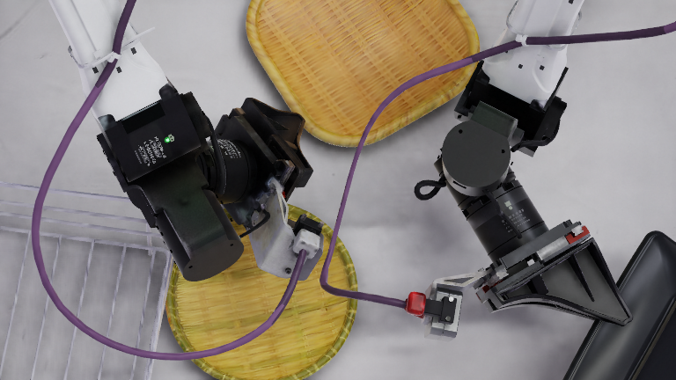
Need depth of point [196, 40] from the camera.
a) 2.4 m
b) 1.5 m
b
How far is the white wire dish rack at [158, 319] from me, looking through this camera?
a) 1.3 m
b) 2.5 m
a
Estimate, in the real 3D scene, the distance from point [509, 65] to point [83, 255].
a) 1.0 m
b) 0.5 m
b
